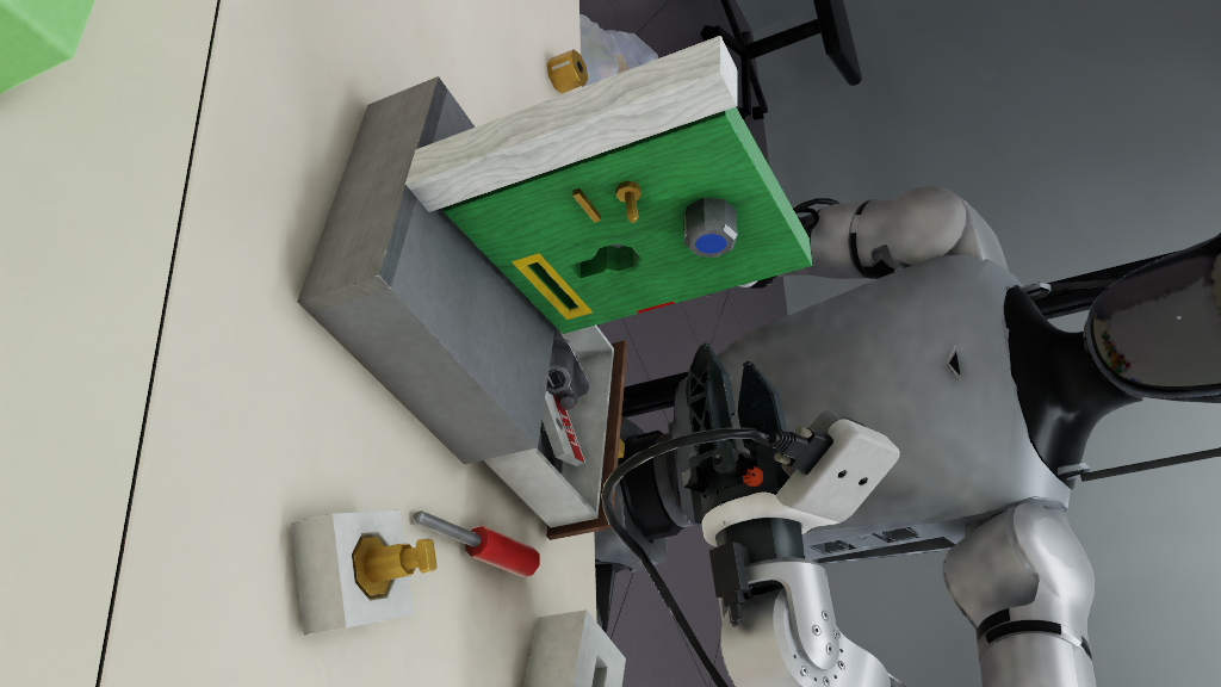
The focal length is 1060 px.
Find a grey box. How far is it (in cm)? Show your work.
Location: (432, 286)
Edges: (413, 415), (697, 44)
Apparent span = sqrt((697 - 413)**2 + (415 - 44)**2) = 467 px
True span ~ 24.6 cm
Depth = focal length * true span / apparent span = 1060 * 24.6 / 467 = 55.8 cm
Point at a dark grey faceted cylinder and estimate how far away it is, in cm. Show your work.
Location: (711, 227)
Edges: (710, 197), (710, 257)
Apparent span = 257 - 197 = 60 px
True span ~ 3.1 cm
Depth = focal length * true span / apparent span = 1060 * 3.1 / 60 = 54.8 cm
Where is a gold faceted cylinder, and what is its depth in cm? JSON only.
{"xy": [575, 69], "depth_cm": 86.9}
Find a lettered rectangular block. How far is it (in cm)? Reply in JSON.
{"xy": [558, 418], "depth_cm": 68.6}
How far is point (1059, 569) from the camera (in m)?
0.690
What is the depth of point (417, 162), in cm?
55.0
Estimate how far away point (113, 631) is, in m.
0.385
